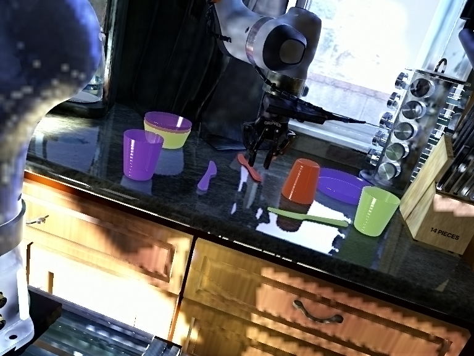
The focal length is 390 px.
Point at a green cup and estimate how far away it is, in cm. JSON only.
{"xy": [375, 207], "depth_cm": 75.6}
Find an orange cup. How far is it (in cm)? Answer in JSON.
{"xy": [307, 175], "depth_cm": 84.0}
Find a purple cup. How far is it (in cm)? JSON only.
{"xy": [144, 144], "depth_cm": 71.7}
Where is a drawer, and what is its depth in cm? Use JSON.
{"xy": [54, 208], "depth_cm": 78.9}
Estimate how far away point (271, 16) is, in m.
1.059
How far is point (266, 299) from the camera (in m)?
0.747
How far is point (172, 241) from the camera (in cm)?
74.8
